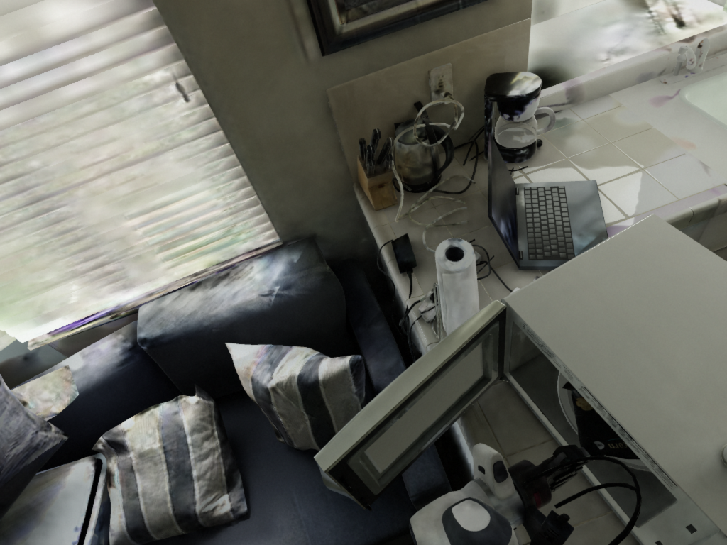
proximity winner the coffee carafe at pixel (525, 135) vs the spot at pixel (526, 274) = spot at pixel (526, 274)
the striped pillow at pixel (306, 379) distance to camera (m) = 1.29
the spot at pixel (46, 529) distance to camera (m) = 1.39
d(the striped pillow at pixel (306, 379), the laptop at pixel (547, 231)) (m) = 0.80
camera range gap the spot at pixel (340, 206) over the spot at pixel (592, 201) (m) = 0.36
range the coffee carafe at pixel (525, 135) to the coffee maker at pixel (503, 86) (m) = 0.17
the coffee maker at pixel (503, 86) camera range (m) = 1.34
